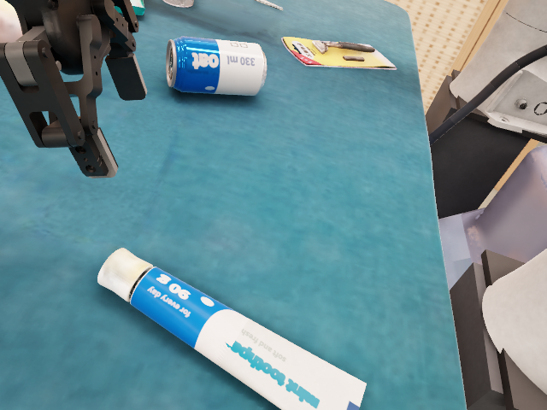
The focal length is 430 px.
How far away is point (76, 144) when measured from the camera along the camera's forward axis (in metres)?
0.244

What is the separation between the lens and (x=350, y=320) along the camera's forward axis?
1.150 feet

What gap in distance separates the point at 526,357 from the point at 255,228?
245mm

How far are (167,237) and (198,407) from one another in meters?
0.145

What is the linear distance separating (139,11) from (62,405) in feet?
1.966

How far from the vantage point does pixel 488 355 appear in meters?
0.360

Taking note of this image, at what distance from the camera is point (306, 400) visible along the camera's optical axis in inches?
11.16

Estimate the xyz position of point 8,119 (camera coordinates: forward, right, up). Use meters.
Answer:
(0.433, -0.264, 0.086)

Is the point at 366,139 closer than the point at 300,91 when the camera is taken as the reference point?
Yes

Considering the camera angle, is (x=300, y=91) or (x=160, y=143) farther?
(x=300, y=91)

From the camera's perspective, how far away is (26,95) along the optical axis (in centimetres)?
22.4

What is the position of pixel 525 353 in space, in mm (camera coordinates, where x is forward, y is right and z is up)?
(343, 199, -117)

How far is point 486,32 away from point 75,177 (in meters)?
1.413

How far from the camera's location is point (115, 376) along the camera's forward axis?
276mm

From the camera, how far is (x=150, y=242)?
0.361m

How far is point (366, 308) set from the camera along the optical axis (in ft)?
1.192

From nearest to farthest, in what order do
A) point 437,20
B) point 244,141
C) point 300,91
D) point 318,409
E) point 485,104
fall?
point 318,409 → point 244,141 → point 300,91 → point 485,104 → point 437,20
